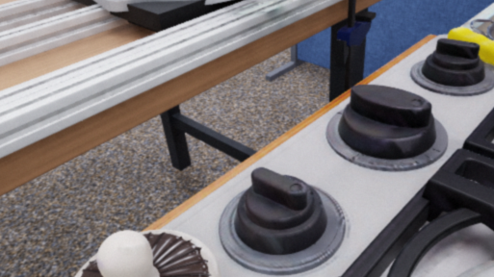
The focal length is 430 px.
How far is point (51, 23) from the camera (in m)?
0.359
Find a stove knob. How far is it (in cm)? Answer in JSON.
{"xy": [402, 115], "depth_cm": 19.5}
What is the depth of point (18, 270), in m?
0.841
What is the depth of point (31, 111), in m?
0.240
